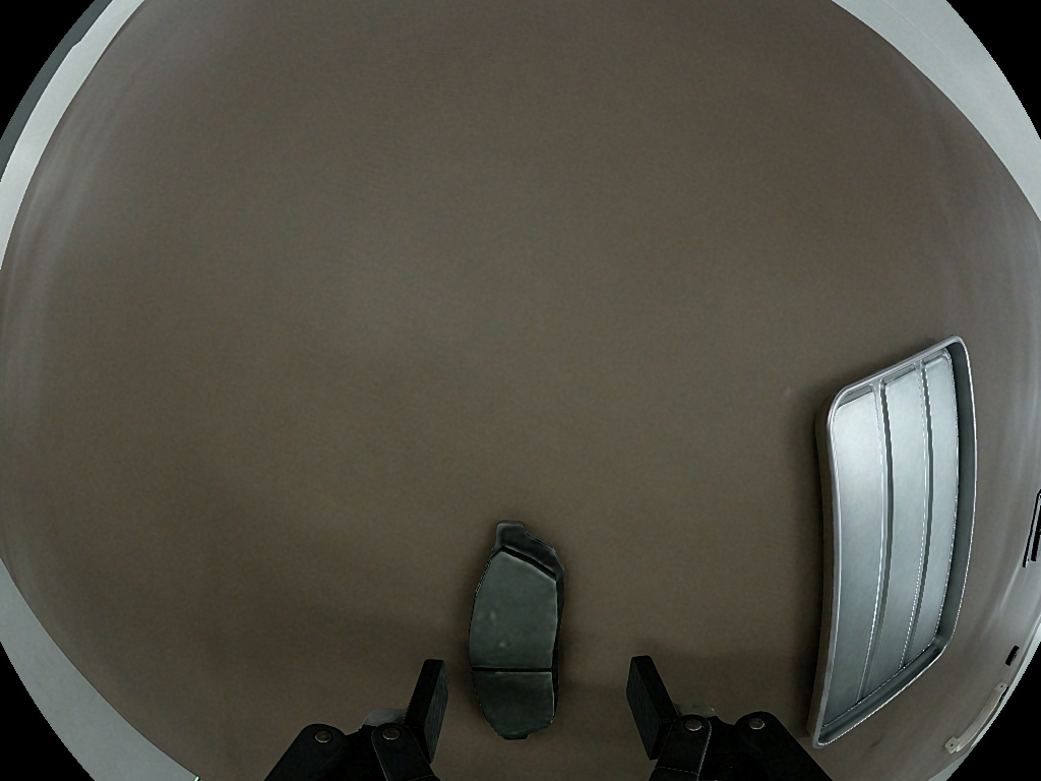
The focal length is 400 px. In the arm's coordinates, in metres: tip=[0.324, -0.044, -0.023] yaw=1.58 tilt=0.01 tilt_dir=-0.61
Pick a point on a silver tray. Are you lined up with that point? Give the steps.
Silver tray: at (886, 460)
Spot straight below the gripper: (536, 663)
Gap right in the picture ≈ 0.178 m
Gap up in the picture ≈ 0.072 m
Picture right, in the arm's axes = (cos(yaw), sin(yaw)) = (cos(1.58), sin(1.58)) = (-0.009, 1.000)
Picture up, in the arm's axes = (-sin(yaw), cos(yaw)) = (-1.000, -0.009)
Move = gap right × picture right + gap up × picture up = 0.178 × (-0.009, 1.000) + 0.072 × (-1.000, -0.009) = (-0.074, 0.177) m
Goal = tip + move = (0.324, -0.044) + (-0.074, 0.177) = (0.250, 0.133) m
Length of the move = √((-0.074)² + 0.177²) = 0.192 m
Lined up (within 0.02 m)? 0.192 ≥ 0.02, so no
